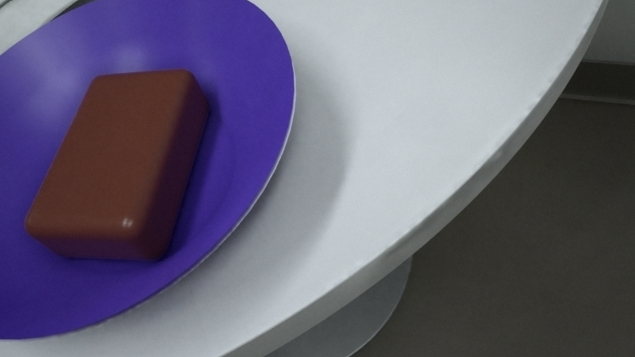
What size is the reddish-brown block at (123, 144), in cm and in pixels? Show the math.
Physical size ~ 10.0 cm
Edge pixels: (89, 258), (145, 71)
Size in the image = sqrt((145 - 89)**2 + (258 - 71)**2) = 195 px
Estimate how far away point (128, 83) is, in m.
0.288
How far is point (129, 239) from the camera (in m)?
0.234
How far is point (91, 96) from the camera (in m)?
0.289
